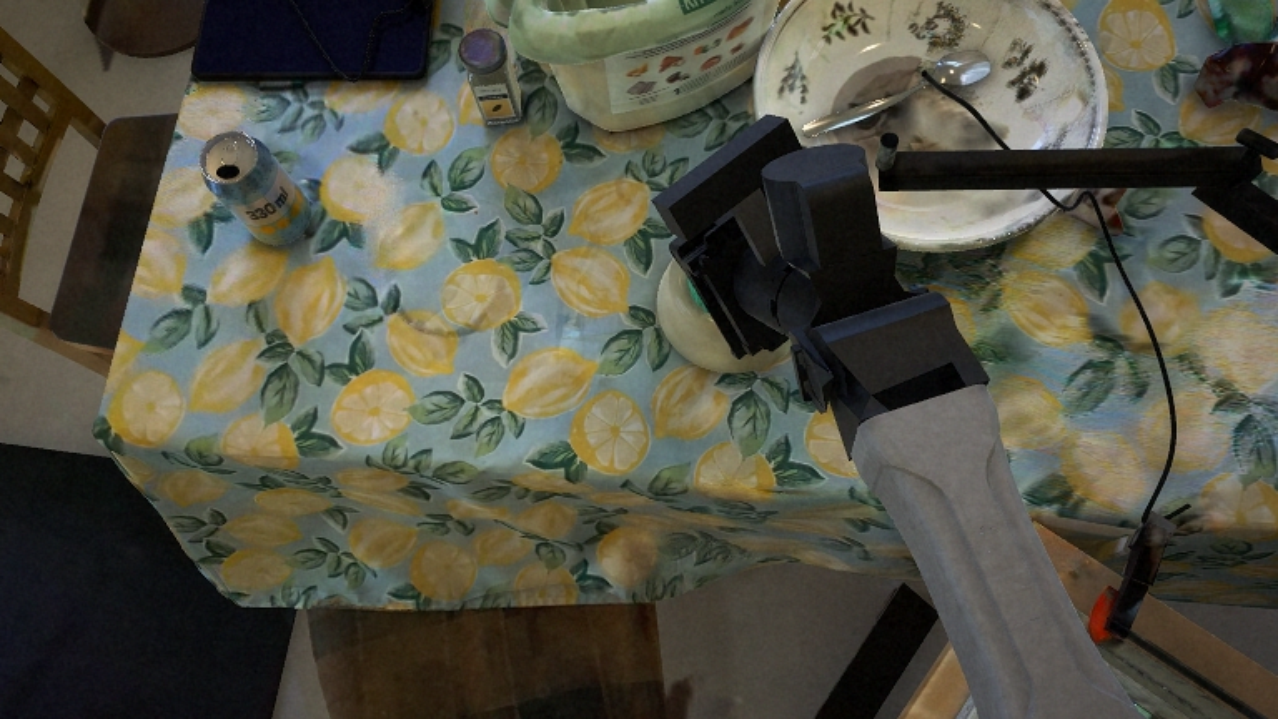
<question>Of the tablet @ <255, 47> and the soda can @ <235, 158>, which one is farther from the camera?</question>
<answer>tablet</answer>
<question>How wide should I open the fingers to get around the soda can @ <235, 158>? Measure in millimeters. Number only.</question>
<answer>65</answer>
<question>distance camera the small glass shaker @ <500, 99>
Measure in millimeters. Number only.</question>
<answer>972</answer>
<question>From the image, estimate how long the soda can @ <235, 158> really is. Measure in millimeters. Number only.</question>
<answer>125</answer>
